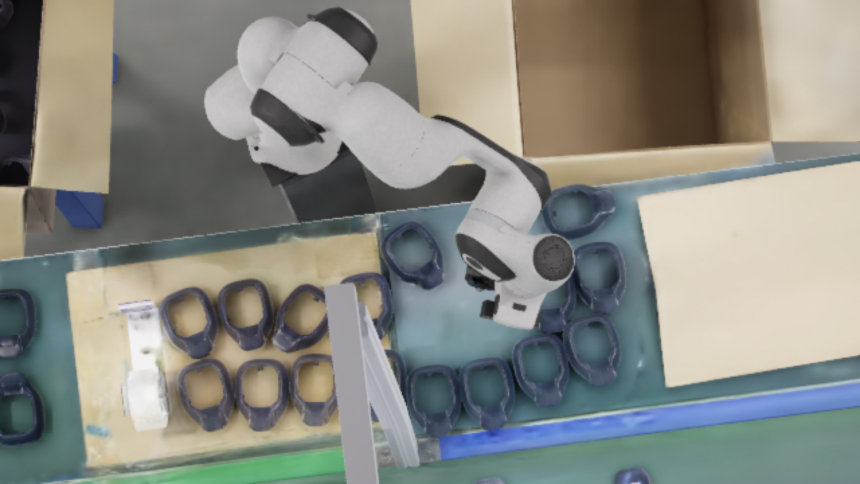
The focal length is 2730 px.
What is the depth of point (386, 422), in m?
3.992
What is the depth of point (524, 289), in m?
4.170
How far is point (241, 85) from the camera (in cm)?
424.7
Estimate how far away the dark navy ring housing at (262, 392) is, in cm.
451.2
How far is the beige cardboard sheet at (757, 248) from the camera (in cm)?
462.1
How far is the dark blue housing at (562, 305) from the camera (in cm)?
449.6
